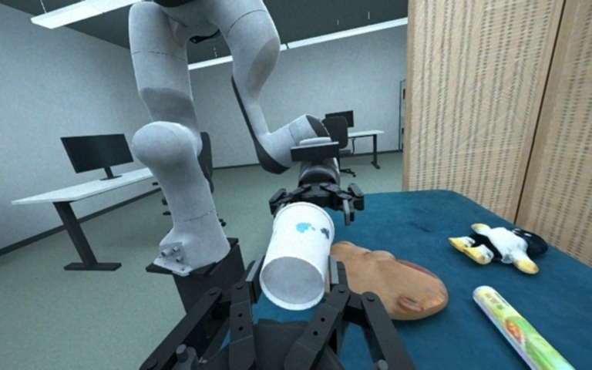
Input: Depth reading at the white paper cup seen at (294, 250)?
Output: 15.7 centimetres
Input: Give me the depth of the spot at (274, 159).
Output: 46.9 centimetres
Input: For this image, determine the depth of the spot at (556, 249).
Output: 46.3 centimetres
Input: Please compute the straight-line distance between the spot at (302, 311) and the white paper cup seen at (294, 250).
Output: 30.4 centimetres
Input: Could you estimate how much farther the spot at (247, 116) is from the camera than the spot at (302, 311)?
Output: 7.7 centimetres
